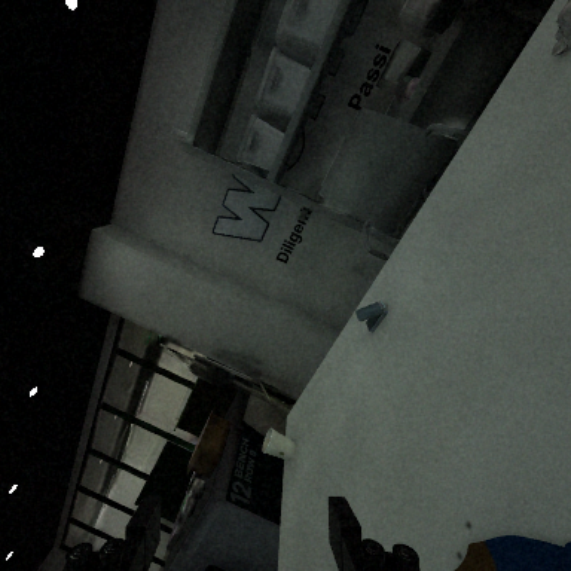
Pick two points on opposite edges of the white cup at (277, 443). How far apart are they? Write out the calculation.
Real size ≈ 9.8 cm
Opposite edges: (264, 439), (294, 449)
Size in the image = √((294 − 264)² + (449 − 439)²) = 32 px
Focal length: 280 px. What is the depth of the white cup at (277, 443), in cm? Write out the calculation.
Depth = focal length × real size ÷ size in the image = 280 × 9.8 ÷ 32 = 85.8 cm
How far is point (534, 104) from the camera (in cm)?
49.1
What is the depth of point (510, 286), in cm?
37.5
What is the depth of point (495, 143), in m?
0.549
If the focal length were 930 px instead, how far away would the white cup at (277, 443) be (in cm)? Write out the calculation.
Depth = focal length × real size ÷ size in the image = 930 × 9.8 ÷ 32 = 284.8 cm
